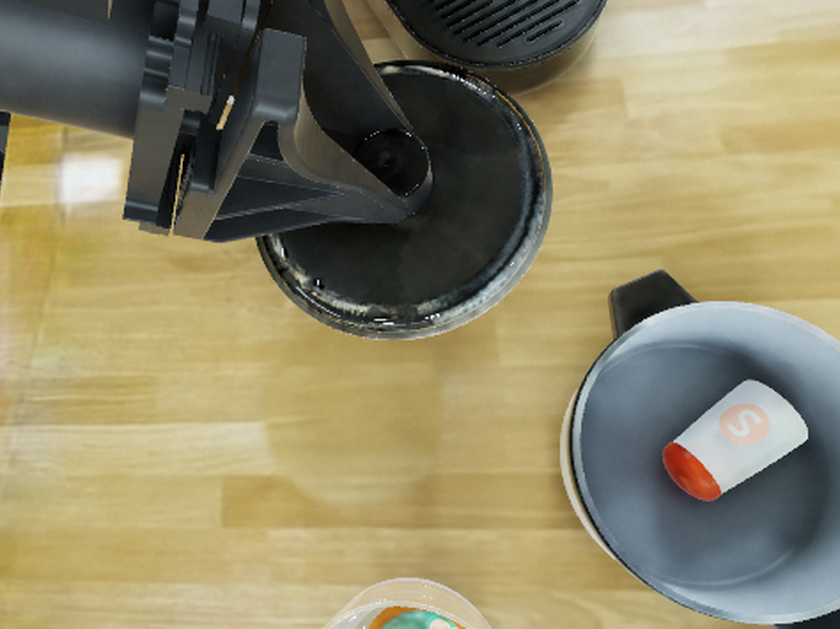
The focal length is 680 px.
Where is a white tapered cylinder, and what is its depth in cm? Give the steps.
Position in the image: (750, 447)
Endpoints: (673, 478), (788, 402)
Span in pixels = √((788 − 673)² + (478 − 402)²) = 138 px
Actual span ≈ 5.7 cm
Depth = focal length × actual span / span in pixels = 680 × 5.7 / 138 = 28.1 cm
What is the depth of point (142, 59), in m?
0.172
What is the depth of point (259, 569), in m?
0.344
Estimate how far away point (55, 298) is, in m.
0.401
